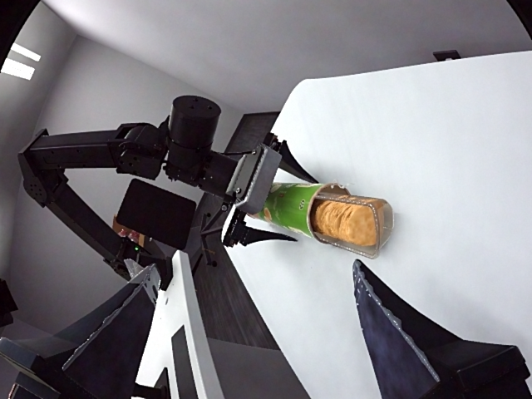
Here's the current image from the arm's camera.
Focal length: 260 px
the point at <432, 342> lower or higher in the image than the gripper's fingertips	Lower.
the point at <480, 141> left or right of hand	Right.
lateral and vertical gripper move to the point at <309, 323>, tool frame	Right 57mm, then down 188mm.
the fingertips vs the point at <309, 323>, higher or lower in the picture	Higher.
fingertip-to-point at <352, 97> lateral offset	Right 144mm.
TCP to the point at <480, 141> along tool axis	105mm.
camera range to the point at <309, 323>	285mm.
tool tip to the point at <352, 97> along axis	346mm.
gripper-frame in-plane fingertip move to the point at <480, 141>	Right 205mm, then up 41mm.
